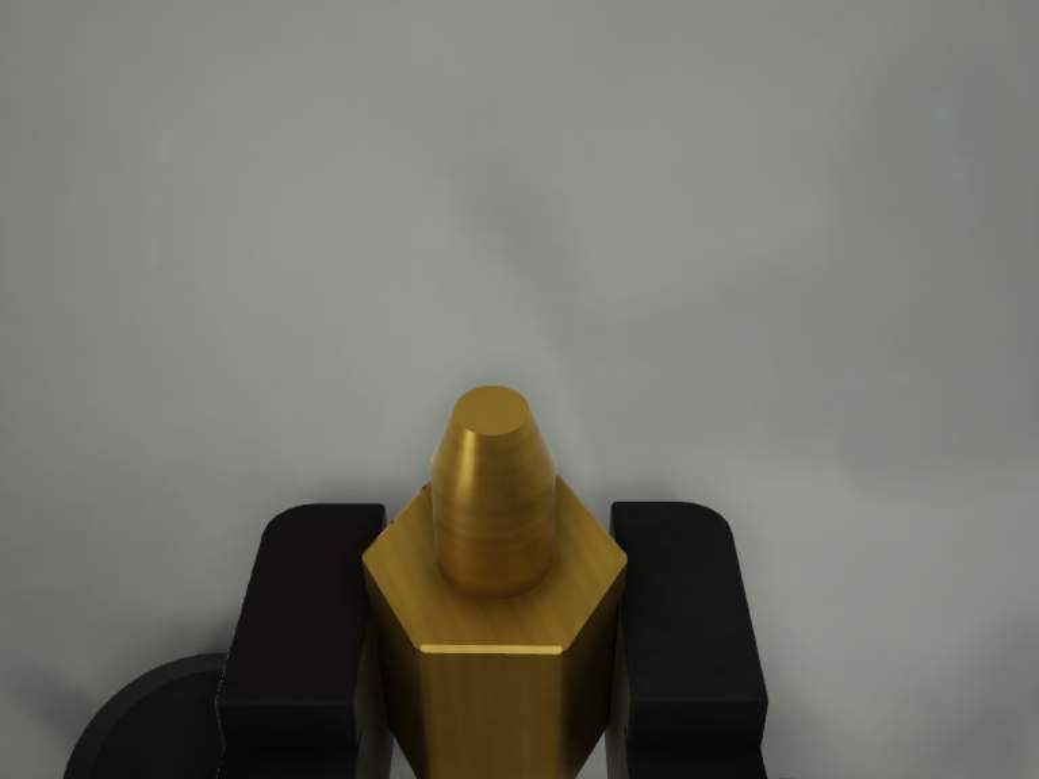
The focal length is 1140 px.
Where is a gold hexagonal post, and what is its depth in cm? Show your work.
Position in the image: (509, 586)
Endpoints: (365, 582), (624, 582)
Size in the image = 624 - 365 = 259 px
Physical size ≈ 1.5 cm
Depth = focal length × physical size / size in the image = 1140 × 1.5 / 259 = 6.6 cm
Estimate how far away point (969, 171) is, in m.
0.075
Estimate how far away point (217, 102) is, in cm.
7.3
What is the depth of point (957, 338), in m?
0.085
